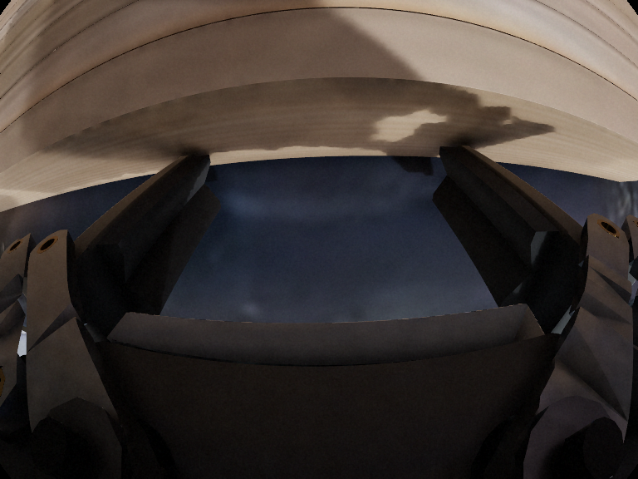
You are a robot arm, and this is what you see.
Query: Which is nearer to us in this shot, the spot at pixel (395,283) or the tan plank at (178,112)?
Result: The tan plank at (178,112) is closer to the camera.
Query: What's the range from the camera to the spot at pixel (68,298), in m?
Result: Around 0.023 metres.
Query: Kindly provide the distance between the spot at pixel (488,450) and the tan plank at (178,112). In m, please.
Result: approx 0.074 metres
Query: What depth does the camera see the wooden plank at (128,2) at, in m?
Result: 0.039 metres from the camera.
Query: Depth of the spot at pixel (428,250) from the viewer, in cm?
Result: That's 11.0 centimetres.
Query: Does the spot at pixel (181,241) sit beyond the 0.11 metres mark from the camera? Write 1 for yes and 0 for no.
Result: 0
